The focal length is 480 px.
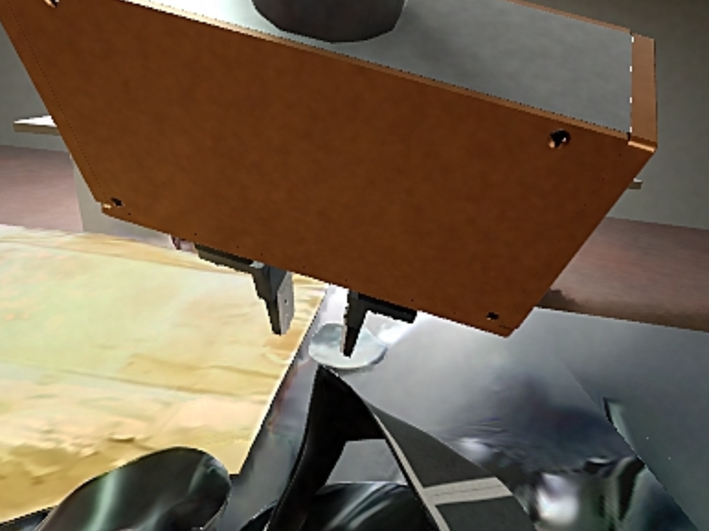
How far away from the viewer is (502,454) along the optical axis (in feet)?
1.66

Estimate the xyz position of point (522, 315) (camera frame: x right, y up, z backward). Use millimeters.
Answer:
(55, -18, -153)

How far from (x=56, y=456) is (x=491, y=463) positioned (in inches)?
17.13

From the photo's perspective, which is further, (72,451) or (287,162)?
(72,451)

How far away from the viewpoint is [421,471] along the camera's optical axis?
0.28 meters

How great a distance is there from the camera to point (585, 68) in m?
0.12

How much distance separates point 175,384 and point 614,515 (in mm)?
495

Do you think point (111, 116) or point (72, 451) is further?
point (72, 451)

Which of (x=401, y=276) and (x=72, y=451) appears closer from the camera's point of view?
(x=401, y=276)

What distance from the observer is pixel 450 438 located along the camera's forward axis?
527mm

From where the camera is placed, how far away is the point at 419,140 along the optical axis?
4.60 inches

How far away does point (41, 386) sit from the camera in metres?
0.53

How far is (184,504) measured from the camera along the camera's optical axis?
359 millimetres

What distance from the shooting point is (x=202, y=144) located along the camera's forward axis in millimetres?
140

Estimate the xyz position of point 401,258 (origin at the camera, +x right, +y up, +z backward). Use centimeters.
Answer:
(1.5, 0.0, -15.0)

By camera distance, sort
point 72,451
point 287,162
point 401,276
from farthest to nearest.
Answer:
point 72,451 > point 401,276 > point 287,162

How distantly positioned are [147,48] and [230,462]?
0.41 metres

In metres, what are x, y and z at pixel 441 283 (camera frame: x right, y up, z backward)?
(0.028, -0.008, -0.154)

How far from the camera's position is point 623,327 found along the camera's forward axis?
2.809ft

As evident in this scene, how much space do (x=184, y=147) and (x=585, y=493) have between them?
1.658 feet

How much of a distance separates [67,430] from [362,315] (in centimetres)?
42.5

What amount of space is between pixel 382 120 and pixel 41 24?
86mm

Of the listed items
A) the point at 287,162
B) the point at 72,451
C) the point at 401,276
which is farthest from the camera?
the point at 72,451
